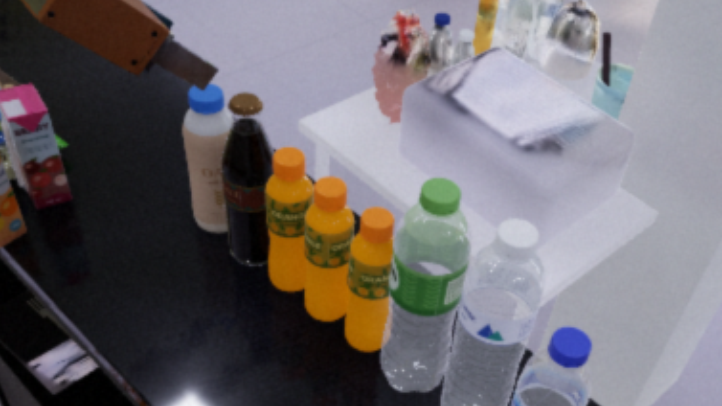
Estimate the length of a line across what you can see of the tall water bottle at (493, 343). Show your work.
Physical span: about 5.8 cm
Edge pixels: (454, 333), (524, 352)
Span in pixels = sqrt((524 - 454)^2 + (352 - 333)^2) = 73 px
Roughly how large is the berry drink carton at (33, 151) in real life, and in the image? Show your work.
Physical span: about 12.7 cm
Edge pixels: (15, 86), (49, 206)
Span in pixels = sqrt((49 - 15)^2 + (206 - 86)^2) = 125 px
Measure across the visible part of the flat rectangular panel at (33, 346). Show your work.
Physical span: about 7.3 cm
Edge pixels: (19, 360), (56, 325)
Span in pixels = sqrt((56 - 19)^2 + (360 - 325)^2) = 51 px
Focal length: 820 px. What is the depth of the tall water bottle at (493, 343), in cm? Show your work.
Depth = focal length * physical span / span in pixels = 820 * 5.8 / 73 = 65.2 cm
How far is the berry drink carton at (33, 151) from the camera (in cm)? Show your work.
Depth = focal length * physical span / span in pixels = 820 * 12.7 / 125 = 83.3 cm
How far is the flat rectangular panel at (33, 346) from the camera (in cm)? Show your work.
Depth = focal length * physical span / span in pixels = 820 * 7.3 / 51 = 117.4 cm
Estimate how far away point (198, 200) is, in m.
0.85
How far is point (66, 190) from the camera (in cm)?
87.5
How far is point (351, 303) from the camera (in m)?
0.76
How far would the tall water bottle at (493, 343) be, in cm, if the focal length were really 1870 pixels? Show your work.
Depth = focal length * physical span / span in pixels = 1870 * 5.8 / 73 = 148.6 cm
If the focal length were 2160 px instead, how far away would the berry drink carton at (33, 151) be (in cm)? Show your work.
Depth = focal length * physical span / span in pixels = 2160 * 12.7 / 125 = 219.5 cm
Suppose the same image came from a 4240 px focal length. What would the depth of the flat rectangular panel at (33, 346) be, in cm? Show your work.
Depth = focal length * physical span / span in pixels = 4240 * 7.3 / 51 = 606.9 cm
